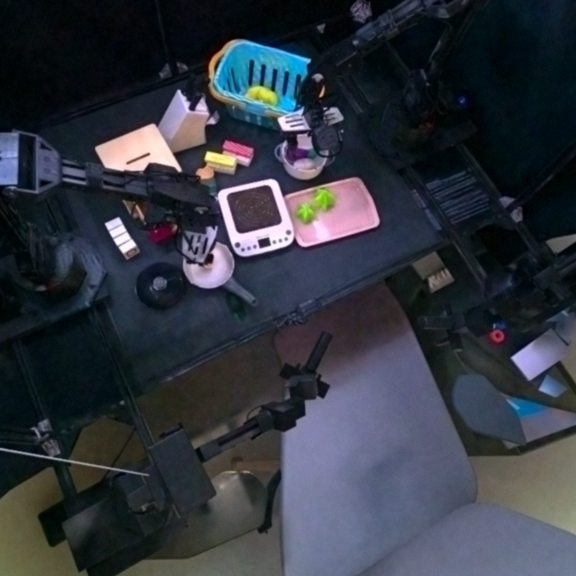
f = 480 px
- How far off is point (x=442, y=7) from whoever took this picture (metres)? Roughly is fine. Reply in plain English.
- Around 0.86 m.
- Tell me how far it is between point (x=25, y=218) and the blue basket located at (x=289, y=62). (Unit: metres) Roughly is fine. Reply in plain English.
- Close to 0.76 m.
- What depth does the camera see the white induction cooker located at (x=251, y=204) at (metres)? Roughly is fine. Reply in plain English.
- Roughly 1.17 m from the viewpoint.
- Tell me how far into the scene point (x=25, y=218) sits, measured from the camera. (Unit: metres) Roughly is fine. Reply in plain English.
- It's roughly 1.16 m from the lens.
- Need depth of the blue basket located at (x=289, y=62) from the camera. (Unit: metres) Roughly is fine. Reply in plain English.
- The depth is 1.23 m.
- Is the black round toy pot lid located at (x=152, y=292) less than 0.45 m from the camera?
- no
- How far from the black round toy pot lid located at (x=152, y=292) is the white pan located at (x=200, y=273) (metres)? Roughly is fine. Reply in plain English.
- I get 0.12 m.
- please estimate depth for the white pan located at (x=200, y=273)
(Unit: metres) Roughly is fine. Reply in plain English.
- Roughly 1.14 m from the viewpoint.
